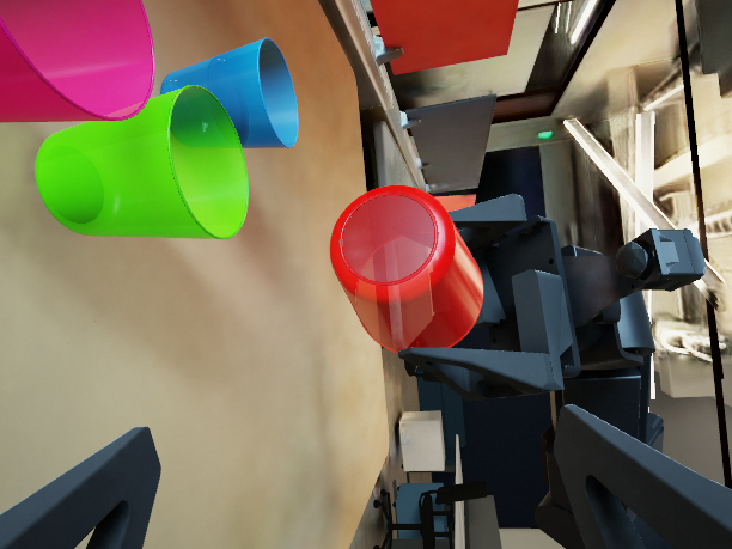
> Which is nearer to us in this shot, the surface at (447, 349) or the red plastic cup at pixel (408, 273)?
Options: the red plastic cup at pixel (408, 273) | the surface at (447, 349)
the red plastic cup at pixel (408, 273)
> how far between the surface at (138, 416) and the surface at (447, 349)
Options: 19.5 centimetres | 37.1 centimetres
19.5 centimetres
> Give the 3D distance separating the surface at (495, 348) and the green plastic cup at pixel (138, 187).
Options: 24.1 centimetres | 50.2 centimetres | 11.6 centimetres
24.1 centimetres
